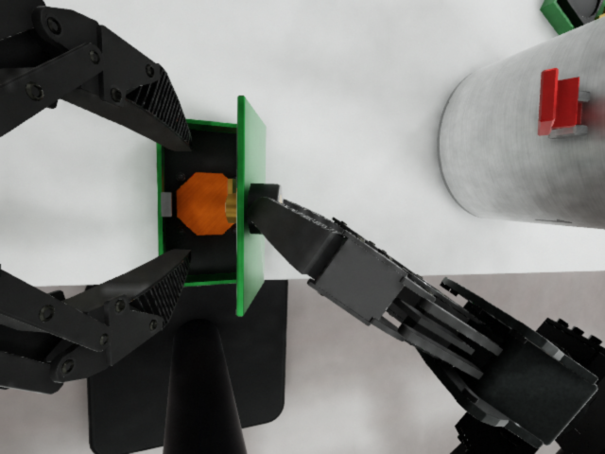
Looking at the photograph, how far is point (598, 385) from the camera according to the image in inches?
8.17

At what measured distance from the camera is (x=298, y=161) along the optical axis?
10.39 inches

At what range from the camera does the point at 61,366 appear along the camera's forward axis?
95 mm

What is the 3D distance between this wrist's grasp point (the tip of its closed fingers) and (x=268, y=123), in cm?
9.9

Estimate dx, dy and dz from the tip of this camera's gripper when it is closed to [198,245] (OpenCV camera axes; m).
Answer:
(-0.006, 0.030, 0.038)

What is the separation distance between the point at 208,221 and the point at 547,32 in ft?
1.363

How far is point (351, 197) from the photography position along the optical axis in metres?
0.284

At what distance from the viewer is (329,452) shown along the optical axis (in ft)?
3.933

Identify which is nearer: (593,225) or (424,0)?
(593,225)

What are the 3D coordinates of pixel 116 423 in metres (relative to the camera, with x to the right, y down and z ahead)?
(-0.510, 0.539, 0.864)

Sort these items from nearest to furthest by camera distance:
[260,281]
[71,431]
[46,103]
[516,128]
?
1. [46,103]
2. [260,281]
3. [516,128]
4. [71,431]

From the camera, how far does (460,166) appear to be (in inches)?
11.34

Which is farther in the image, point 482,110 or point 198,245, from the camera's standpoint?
point 482,110

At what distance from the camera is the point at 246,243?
0.166 m

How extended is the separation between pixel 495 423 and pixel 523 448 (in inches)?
2.01

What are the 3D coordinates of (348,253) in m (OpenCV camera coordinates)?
(0.020, 0.011, 0.136)

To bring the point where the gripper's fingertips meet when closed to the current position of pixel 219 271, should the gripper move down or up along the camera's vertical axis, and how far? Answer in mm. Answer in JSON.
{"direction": "down", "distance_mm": 50}

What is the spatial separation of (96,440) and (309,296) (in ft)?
2.349

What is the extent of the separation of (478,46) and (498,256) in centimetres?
22.3

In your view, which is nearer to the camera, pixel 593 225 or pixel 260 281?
pixel 260 281

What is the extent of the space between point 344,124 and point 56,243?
23.5 cm

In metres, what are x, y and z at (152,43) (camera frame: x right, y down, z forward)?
(-0.104, -0.128, 0.219)

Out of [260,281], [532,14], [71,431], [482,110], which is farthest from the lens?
[71,431]

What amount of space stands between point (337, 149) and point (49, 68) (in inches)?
8.48

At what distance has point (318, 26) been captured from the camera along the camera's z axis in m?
0.258

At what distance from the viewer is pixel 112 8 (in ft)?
0.687

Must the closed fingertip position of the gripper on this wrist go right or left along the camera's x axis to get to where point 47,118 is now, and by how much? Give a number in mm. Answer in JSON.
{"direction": "left", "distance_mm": 94}
